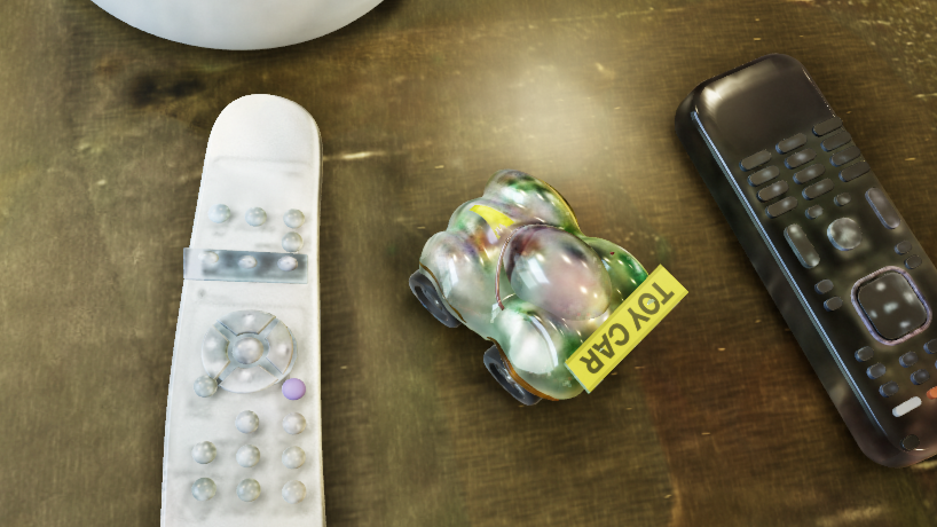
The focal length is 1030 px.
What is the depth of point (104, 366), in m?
0.338
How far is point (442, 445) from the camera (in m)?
0.344
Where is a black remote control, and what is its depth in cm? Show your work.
Position in the image: (907, 372)
Edges: (771, 296), (903, 218)
Span in pixels = sqrt((903 - 771)^2 + (296 - 218)^2) = 153 px
Real span: about 5.8 cm
Depth = focal length * real span / span in pixels = 1030 * 5.8 / 153 = 39.0 cm
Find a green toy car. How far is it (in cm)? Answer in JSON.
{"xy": [502, 242], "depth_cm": 33.9}
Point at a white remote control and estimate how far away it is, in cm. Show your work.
Position in the image: (245, 278)
Edges: (174, 349), (320, 349)
Span in pixels = 320 - 174 = 146 px
Real span: about 4.5 cm
Depth = focal length * real span / span in pixels = 1030 * 4.5 / 146 = 31.7 cm
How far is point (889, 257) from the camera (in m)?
0.379
